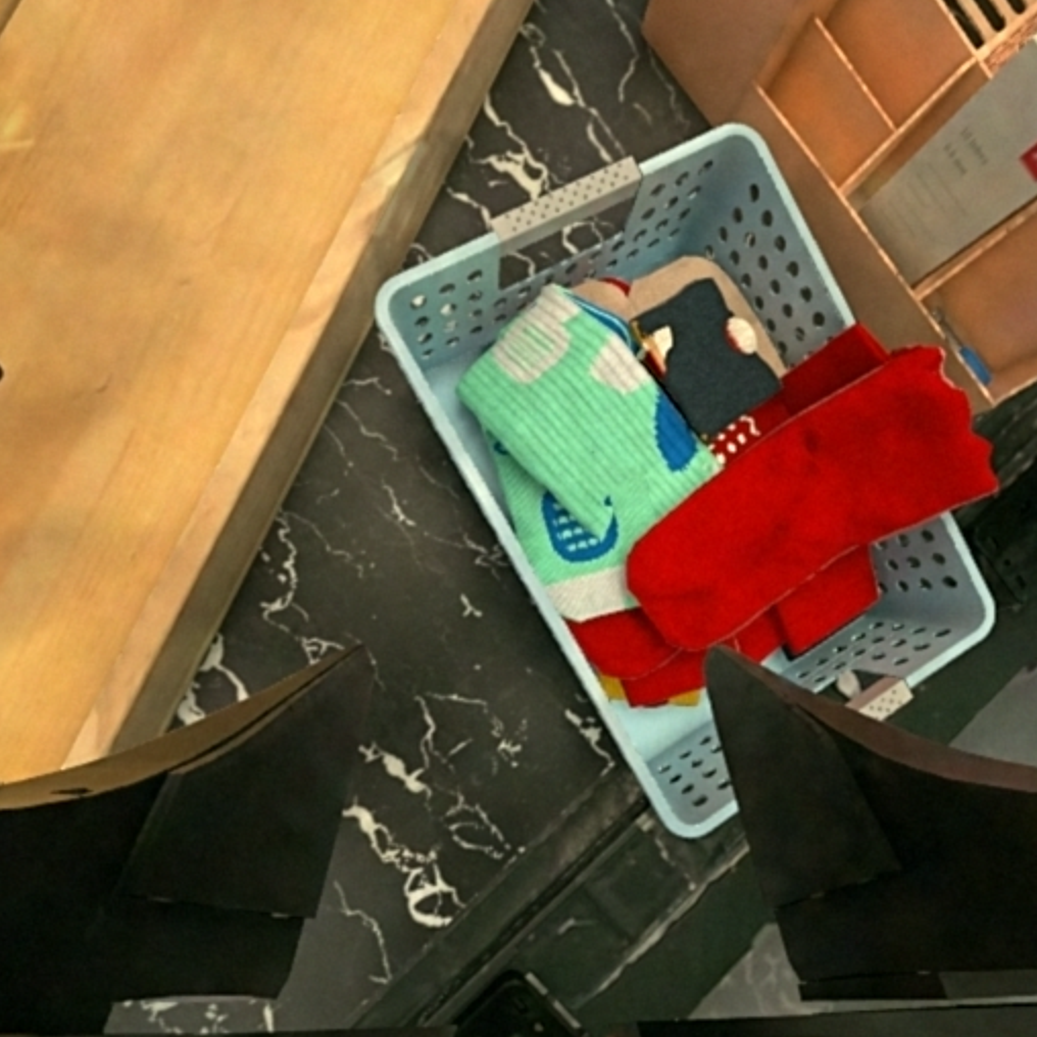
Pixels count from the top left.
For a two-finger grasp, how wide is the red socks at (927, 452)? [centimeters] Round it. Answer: about 8 centimeters
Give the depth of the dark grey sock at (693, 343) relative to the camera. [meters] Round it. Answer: about 0.28 meters
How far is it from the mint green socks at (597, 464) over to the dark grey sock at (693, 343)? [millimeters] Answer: about 80 millimeters
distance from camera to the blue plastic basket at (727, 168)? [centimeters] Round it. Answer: about 29 centimeters
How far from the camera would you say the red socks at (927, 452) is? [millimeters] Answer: about 255 millimeters
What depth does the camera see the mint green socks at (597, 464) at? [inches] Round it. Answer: about 11 inches
